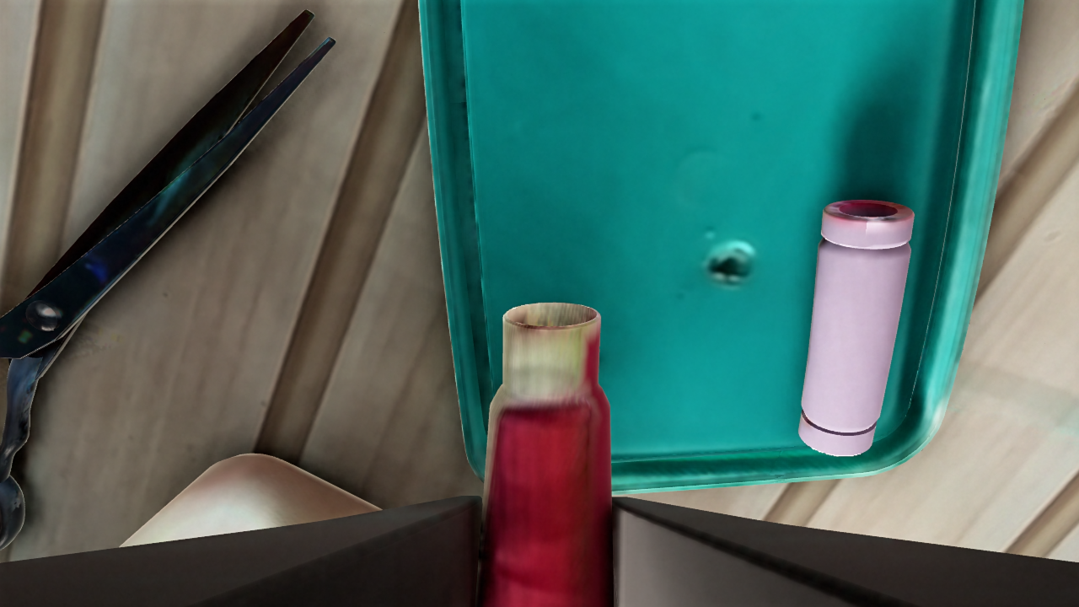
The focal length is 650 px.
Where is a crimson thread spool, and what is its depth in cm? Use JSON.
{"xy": [523, 510], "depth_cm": 5.5}
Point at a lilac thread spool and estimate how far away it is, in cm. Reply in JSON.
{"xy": [851, 331], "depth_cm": 10.7}
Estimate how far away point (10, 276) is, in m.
0.131
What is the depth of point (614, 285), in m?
0.120
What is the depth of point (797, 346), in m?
0.124
